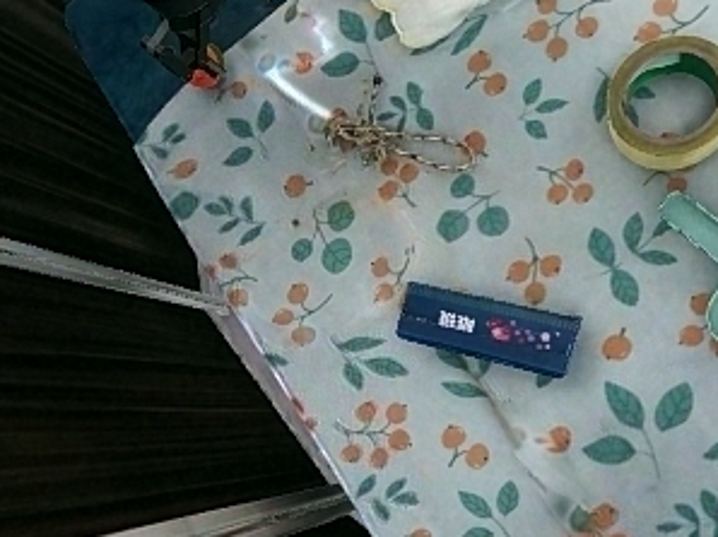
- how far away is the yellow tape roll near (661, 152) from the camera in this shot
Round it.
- 75 centimeters
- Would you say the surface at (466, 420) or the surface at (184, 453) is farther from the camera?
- the surface at (184, 453)
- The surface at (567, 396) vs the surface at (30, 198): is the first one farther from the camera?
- no
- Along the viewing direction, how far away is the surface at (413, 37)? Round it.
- 88 centimeters
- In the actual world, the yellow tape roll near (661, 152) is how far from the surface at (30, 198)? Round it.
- 86 centimeters
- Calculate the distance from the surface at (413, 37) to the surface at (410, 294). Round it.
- 26 centimeters
